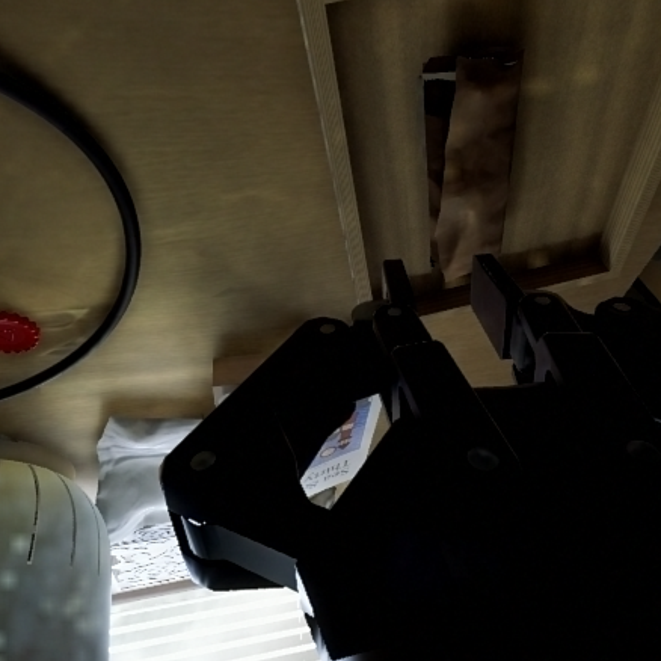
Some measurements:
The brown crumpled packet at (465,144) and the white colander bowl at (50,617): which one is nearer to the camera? The brown crumpled packet.
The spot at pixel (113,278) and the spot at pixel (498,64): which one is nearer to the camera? The spot at pixel (498,64).
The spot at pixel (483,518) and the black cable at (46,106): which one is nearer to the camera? The spot at pixel (483,518).
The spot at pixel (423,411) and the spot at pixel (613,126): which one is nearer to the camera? The spot at pixel (423,411).
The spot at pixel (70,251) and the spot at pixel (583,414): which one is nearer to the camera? The spot at pixel (583,414).
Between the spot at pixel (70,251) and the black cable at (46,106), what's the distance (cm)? 8.2 centimetres.
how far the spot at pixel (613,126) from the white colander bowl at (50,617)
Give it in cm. 41.5 centimetres.
